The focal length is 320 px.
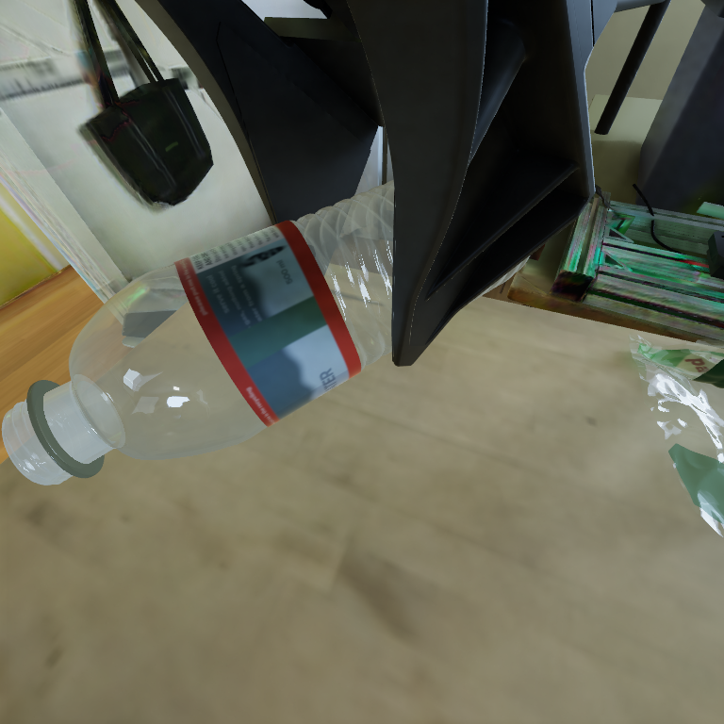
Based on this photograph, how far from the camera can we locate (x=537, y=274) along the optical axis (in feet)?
1.539

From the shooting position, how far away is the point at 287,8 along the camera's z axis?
130.6 centimetres

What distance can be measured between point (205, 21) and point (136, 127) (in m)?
1.462

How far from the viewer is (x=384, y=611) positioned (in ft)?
0.440

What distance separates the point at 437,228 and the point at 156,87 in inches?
64.83

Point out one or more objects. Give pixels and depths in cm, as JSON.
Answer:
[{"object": "plastic bottle", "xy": [292, 326], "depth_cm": 9.3}]

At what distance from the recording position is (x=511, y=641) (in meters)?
0.127

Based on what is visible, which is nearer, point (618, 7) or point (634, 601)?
point (634, 601)

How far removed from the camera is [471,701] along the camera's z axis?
117mm

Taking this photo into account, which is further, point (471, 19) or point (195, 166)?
point (195, 166)

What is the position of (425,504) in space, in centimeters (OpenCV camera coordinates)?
(3.2, 7.2, 16.1)

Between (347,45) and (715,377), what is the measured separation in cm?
22.5

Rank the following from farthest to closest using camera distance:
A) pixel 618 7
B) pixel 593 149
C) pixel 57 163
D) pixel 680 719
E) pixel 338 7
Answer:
pixel 57 163, pixel 593 149, pixel 618 7, pixel 680 719, pixel 338 7

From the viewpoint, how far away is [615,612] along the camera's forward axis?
0.432 ft

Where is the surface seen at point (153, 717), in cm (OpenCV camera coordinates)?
(-7.7, 13.1, 11.7)

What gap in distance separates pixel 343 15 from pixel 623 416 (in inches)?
8.91

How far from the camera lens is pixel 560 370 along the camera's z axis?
0.212 metres

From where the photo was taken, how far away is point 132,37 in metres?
1.058
